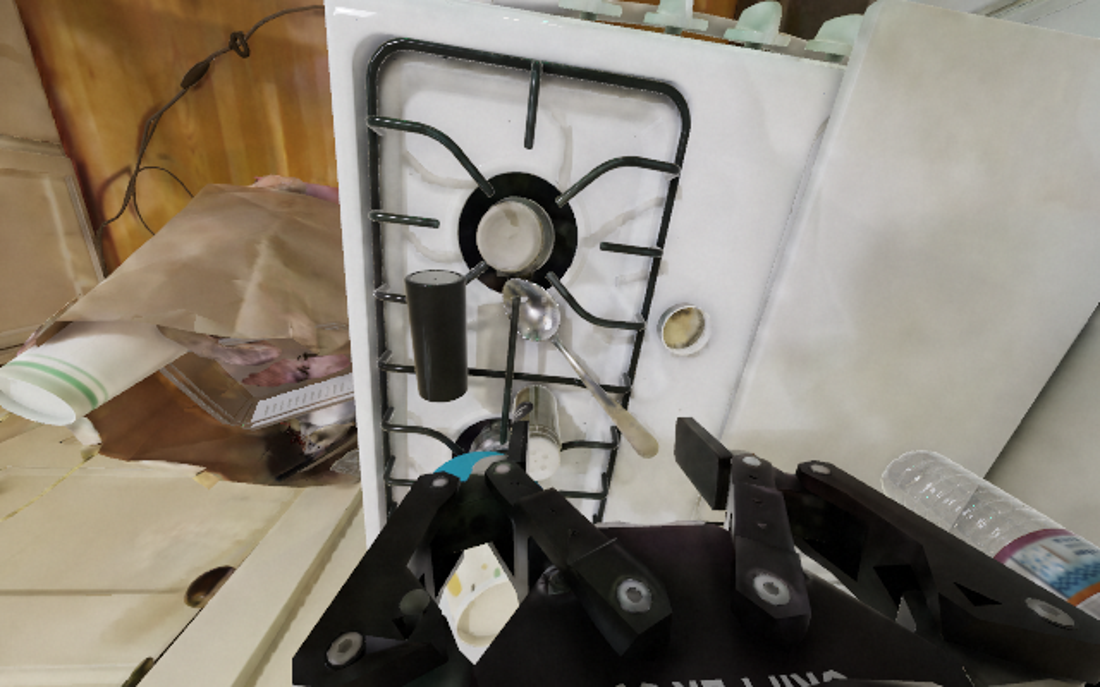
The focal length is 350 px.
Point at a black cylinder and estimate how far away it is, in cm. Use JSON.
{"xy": [442, 301], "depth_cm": 22.7}
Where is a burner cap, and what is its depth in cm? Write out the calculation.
Position in the image: (502, 236)
Opposite edges: (488, 210), (542, 265)
Apparent span = √((542 - 488)² + (265 - 210)²) = 77 px
Real span ≈ 6.3 cm
Depth = focal length · real span / apparent span = 350 · 6.3 / 77 = 28.6 cm
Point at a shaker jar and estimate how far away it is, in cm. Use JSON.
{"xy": [542, 418], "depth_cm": 29.3}
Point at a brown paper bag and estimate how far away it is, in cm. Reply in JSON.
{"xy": [258, 275], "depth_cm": 39.6}
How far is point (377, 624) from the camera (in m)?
0.062
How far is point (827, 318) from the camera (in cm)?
29.9
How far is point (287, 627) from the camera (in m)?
0.412
